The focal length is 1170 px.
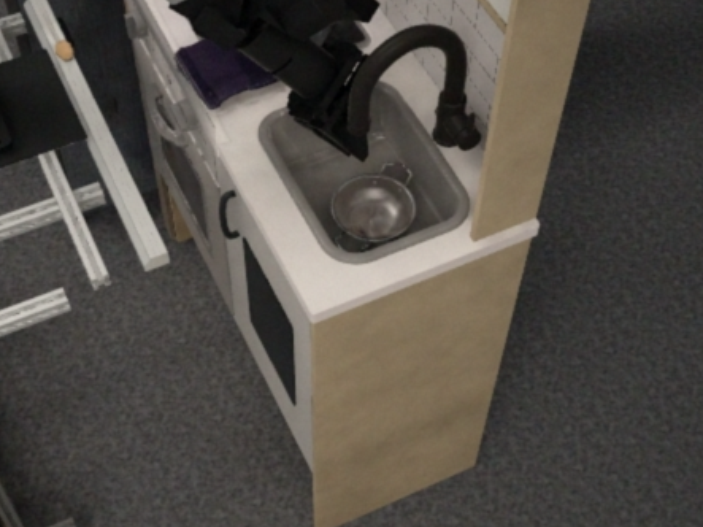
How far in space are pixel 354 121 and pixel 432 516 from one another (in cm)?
76.0

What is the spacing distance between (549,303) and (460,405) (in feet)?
1.476

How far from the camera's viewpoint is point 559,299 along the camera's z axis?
2.019 m

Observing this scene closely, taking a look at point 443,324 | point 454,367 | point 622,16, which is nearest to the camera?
point 443,324

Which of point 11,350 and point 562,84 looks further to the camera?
point 11,350

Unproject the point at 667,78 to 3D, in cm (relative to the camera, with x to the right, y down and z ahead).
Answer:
(62.0, -36.3, 232.4)

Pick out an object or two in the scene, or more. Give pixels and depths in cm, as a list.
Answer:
- metal pan [364, 199]: 139.8 cm
- toy oven door [191, 189]: 168.7 cm

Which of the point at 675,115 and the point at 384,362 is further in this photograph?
the point at 675,115

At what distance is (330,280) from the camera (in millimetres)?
1258

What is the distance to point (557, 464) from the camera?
72.45 inches

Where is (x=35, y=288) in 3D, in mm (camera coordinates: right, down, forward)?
(-550, 43, 2009)

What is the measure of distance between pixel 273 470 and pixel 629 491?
551 millimetres

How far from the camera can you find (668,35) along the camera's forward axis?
239.3 cm

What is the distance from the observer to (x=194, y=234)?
1.788 meters

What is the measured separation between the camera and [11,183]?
7.026 ft

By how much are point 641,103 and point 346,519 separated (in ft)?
3.404

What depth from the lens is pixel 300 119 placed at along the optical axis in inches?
52.33

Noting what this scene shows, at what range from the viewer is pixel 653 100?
90.12 inches
